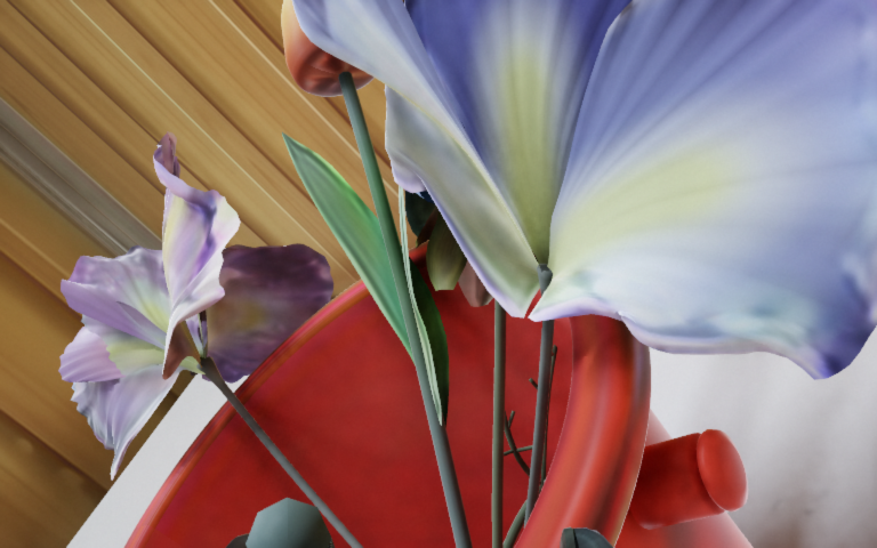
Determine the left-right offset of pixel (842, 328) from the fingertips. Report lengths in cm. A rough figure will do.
7 cm right.
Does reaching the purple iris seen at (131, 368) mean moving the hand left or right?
Left.
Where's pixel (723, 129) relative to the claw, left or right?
Right.
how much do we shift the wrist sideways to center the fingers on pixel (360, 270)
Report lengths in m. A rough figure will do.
0.02 m left.
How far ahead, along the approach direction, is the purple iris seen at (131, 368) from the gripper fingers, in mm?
About 204 mm.
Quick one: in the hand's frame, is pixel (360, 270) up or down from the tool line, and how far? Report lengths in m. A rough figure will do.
0.06 m down.
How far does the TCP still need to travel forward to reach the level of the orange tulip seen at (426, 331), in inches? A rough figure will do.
About 7 in.
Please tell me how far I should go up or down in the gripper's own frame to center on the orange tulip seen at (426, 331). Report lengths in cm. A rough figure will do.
7 cm down.
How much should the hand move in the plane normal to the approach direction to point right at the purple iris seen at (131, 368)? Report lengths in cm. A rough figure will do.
10 cm left, then 10 cm down.
